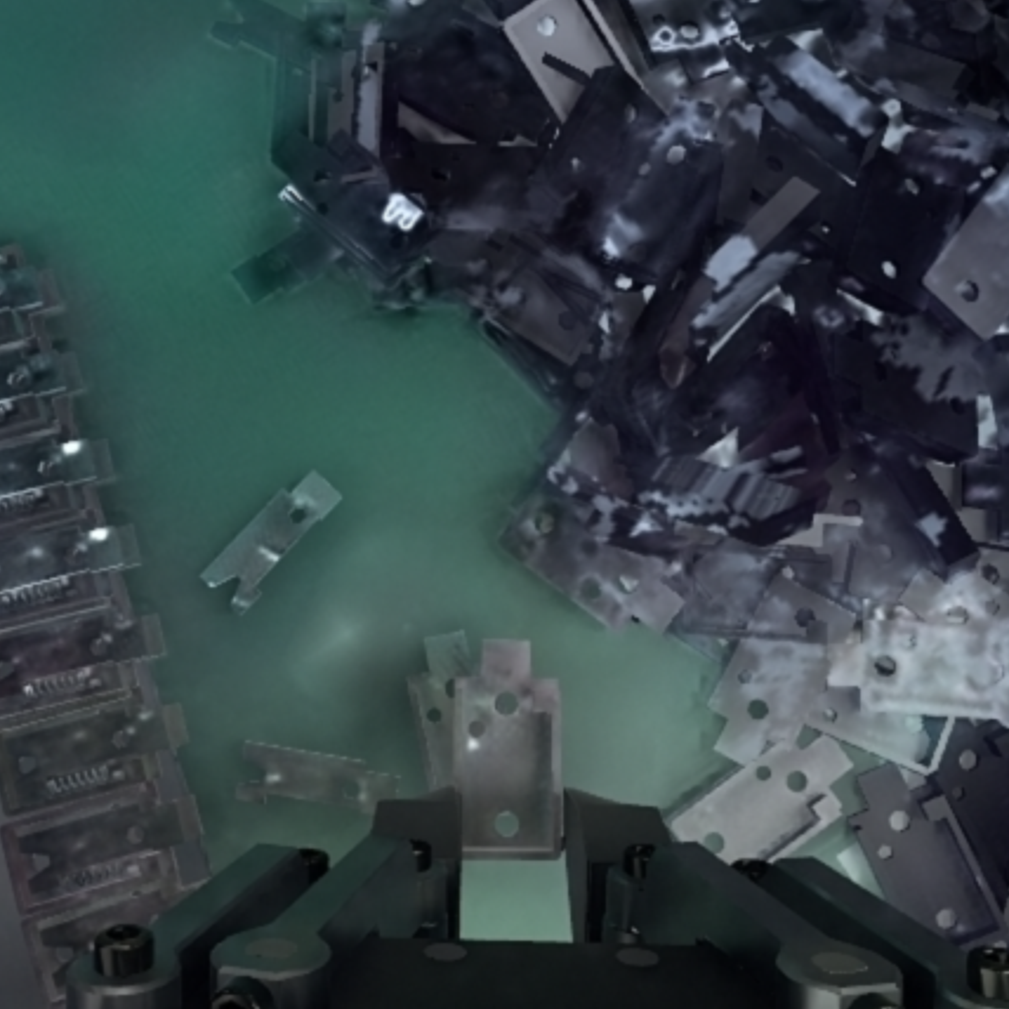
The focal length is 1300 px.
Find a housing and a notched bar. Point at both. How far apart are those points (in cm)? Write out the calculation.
Housing: pixel (27, 566), depth: about 26.4 cm
Notched bar: pixel (258, 533), depth: about 26.8 cm
Difference across the image: about 4.7 cm
Depth difference = 26.8 - 26.4 = 0.4 cm
Distance = sqrt(difference across the image^2 + depth difference^2) = sqrt(4.7^2 + 0.4^2) = 4.7 cm
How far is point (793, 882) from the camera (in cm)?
14.3
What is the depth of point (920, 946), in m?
0.12
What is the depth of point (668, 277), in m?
0.26
